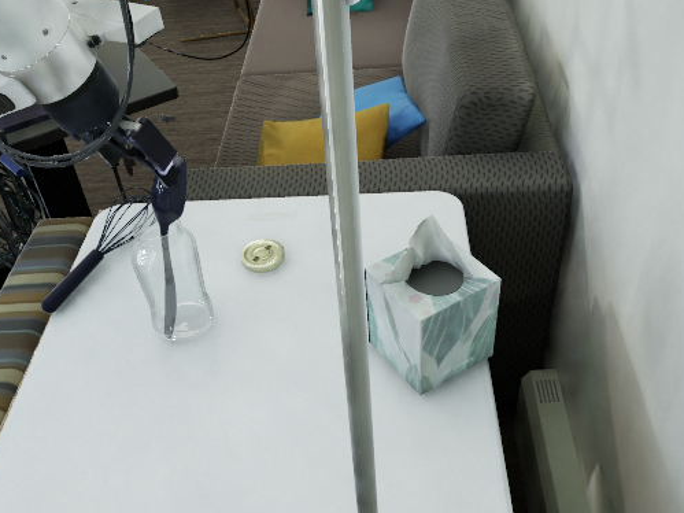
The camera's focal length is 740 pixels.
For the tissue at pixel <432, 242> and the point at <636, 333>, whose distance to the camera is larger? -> the point at <636, 333>
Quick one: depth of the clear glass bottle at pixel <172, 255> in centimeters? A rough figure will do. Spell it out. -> eighty-nine centimetres
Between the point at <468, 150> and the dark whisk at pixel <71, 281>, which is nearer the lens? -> the dark whisk at pixel <71, 281>
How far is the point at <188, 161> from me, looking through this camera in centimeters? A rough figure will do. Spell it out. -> two hundred fifty-seven centimetres
